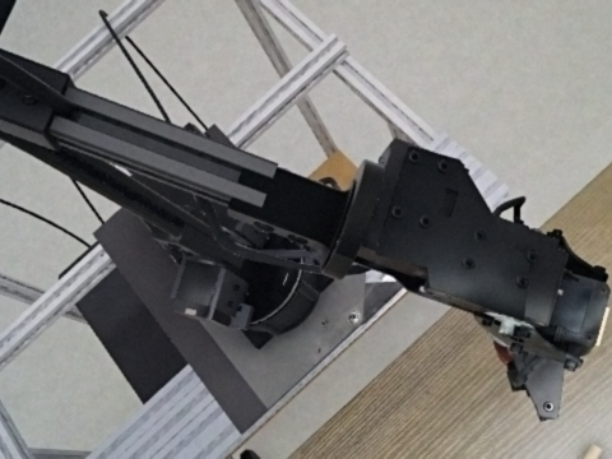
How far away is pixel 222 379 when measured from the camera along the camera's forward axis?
601mm

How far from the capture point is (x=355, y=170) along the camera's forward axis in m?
1.242

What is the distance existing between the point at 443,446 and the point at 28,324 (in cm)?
39.6

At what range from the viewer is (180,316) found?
630 millimetres

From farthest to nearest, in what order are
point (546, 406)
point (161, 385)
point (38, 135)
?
point (161, 385) → point (546, 406) → point (38, 135)

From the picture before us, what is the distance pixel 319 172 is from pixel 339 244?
1.000 meters

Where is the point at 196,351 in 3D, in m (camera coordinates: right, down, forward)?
(-0.094, 0.105, 0.615)

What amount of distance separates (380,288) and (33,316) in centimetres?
33.7

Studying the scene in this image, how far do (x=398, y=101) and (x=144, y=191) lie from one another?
322mm

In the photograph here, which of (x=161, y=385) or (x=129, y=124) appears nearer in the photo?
(x=129, y=124)

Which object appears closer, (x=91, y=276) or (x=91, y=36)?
(x=91, y=276)

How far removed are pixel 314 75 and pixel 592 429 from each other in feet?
1.284

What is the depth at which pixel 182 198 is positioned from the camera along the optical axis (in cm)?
60.7

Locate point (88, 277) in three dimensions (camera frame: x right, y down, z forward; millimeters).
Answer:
(-205, 45, 676)

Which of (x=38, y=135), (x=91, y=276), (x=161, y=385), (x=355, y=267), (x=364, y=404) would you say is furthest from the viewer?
(x=161, y=385)

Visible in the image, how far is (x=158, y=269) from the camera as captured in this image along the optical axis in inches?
25.62

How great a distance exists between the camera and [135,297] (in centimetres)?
93.6

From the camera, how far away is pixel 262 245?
53.4cm

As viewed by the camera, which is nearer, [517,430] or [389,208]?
[389,208]

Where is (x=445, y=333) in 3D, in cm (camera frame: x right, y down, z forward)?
(11.1, 8.3, 56.8)

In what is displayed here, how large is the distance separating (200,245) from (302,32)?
0.335 meters

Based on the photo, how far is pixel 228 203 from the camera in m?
0.288

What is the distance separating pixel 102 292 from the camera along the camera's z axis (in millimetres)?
952
